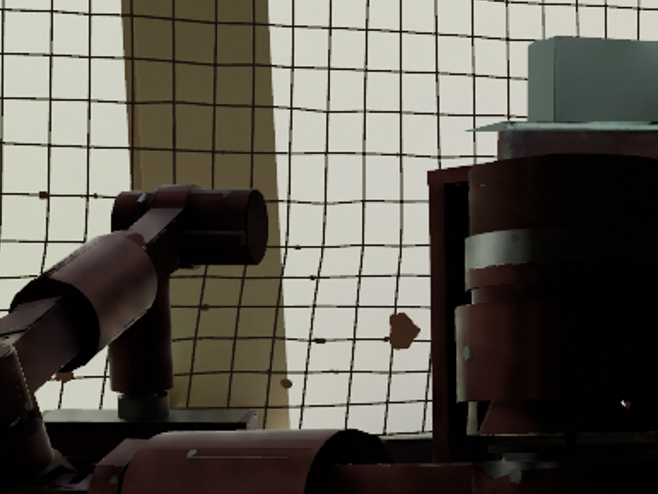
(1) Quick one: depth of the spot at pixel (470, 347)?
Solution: 82.1 centimetres
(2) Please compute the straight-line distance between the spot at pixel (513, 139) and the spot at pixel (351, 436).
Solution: 84.3 centimetres
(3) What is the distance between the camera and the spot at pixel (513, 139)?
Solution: 172.4 centimetres
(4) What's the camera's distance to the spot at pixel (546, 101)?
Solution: 177.9 centimetres
